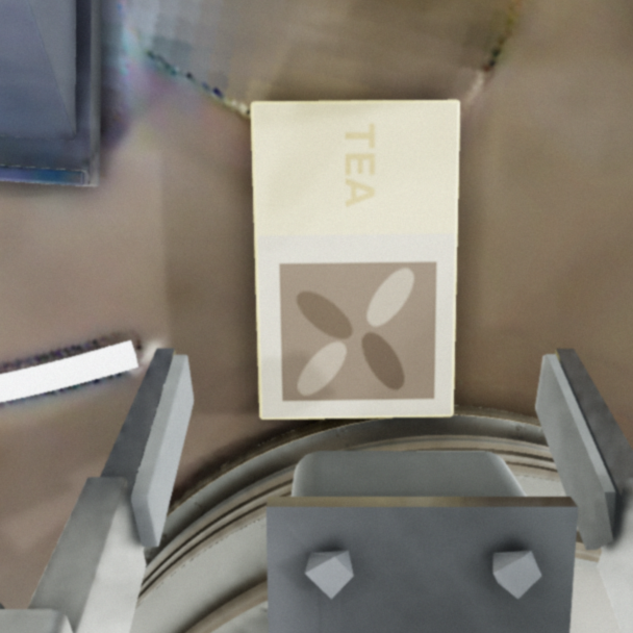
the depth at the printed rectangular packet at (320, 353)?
20.3 cm
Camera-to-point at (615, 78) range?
21.1 cm
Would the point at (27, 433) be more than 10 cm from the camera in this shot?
yes
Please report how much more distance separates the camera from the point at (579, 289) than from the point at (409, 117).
3.0 cm
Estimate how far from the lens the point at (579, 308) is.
22.3 cm
